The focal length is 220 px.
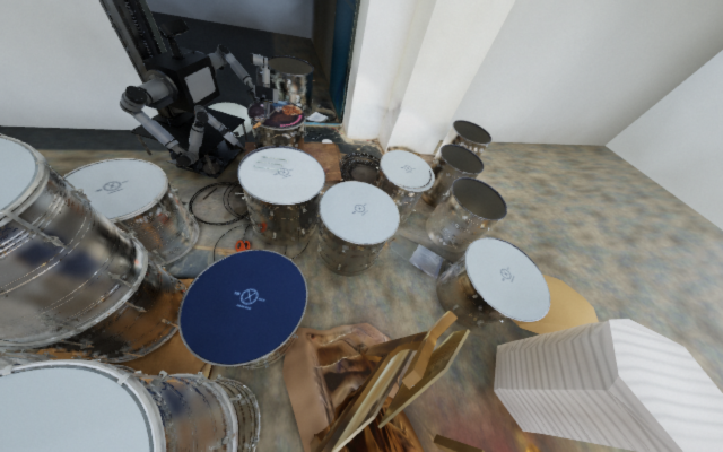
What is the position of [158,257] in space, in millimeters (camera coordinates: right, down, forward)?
(-1141, 175, 1235)

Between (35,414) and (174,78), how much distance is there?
59.14 inches

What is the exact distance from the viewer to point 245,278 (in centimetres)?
90.8

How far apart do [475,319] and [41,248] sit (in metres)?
1.762

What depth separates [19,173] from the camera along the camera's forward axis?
510mm

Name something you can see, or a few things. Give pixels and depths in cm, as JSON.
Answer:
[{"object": "drum", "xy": [237, 303], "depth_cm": 84.5}, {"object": "blue door", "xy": [342, 23], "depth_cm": 215.8}]

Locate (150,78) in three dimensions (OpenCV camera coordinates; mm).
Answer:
(-1131, -792, 1178)

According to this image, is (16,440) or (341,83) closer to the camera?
(16,440)

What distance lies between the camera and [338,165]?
2.131 metres

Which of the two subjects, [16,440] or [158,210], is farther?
[158,210]

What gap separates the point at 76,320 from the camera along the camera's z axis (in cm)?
68.0

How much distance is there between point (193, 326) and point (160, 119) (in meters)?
1.555

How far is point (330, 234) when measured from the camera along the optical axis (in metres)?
1.197

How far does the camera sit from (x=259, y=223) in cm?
136.3

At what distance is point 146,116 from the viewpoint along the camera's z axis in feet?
3.779

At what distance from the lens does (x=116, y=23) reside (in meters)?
1.142

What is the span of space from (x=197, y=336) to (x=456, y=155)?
221.2 centimetres
